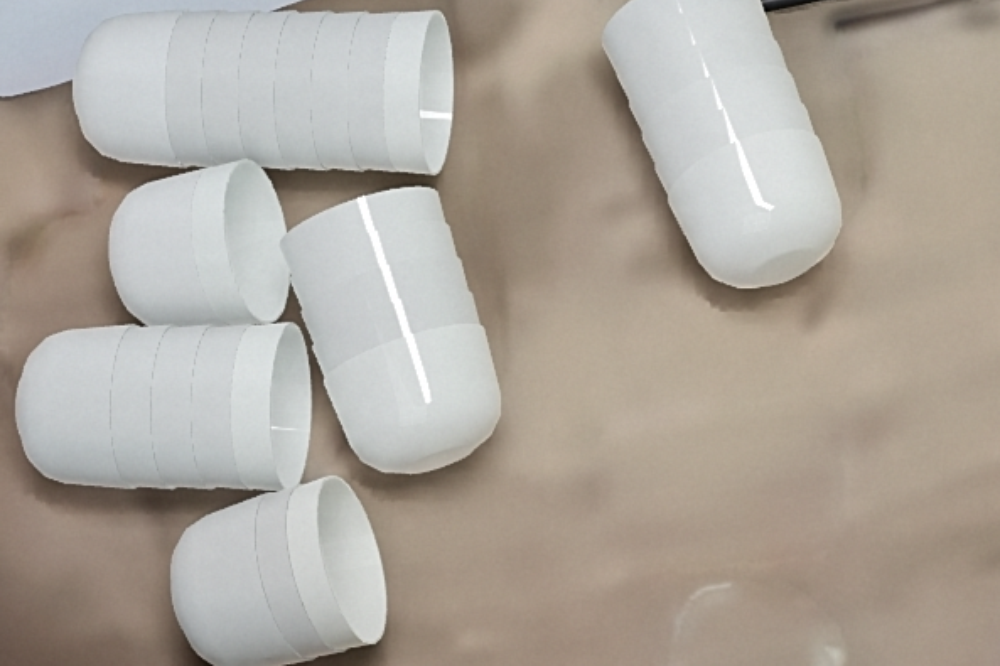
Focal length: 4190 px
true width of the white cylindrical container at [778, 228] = 4 centimeters
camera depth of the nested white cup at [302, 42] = 115 centimeters
